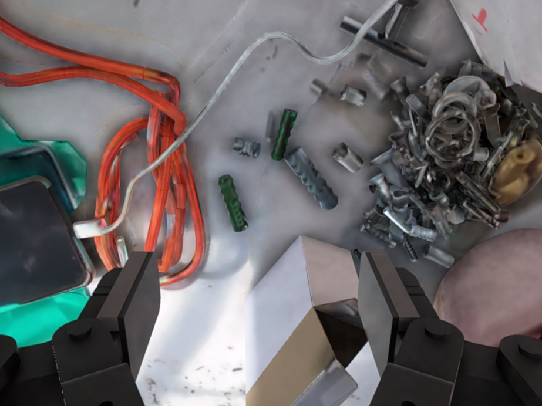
Query: Depth reading at the short green wall plug seen at [284, 134]?
Result: 27.7 cm
Query: Estimate the camera's range to point [355, 287].
Result: 27.1 cm
Query: Say whether the orange coiled cable seen at [173, 121] is located less than 62 cm from the camera that shot this.
Result: Yep
Query: How far apart are the orange coiled cable seen at [173, 121] and the short green wall plug seen at [284, 134] in real space, point to point?
Result: 6.3 cm
Query: is point [151, 303] more distant from the lens than point [56, 142]
Result: Nope
Query: Say the depth of point [492, 175].
Result: 27.8 cm
Query: Could you tell me how far apart point [56, 142] and point [344, 151] really are?
Result: 16.6 cm
Query: how far point [355, 287] from point [492, 175]
Result: 10.0 cm
